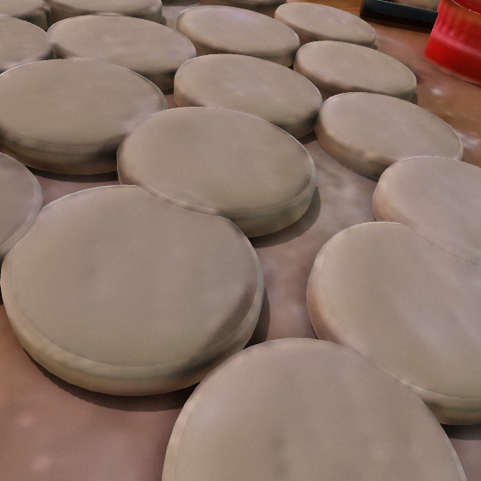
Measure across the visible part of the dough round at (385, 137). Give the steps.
Physical span ≈ 6.2 cm
Endpoints: (318, 115), (445, 158)
Span in pixels = √((445 - 318)² + (158 - 115)²) = 134 px
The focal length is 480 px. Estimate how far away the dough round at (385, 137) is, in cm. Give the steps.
Depth = focal length × physical span / span in pixels = 480 × 6.2 / 134 = 22.2 cm
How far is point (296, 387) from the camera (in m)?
0.117
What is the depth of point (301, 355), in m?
0.124
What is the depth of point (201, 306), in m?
0.130
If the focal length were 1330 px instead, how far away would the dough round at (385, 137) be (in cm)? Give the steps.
Depth = focal length × physical span / span in pixels = 1330 × 6.2 / 134 = 61.5 cm
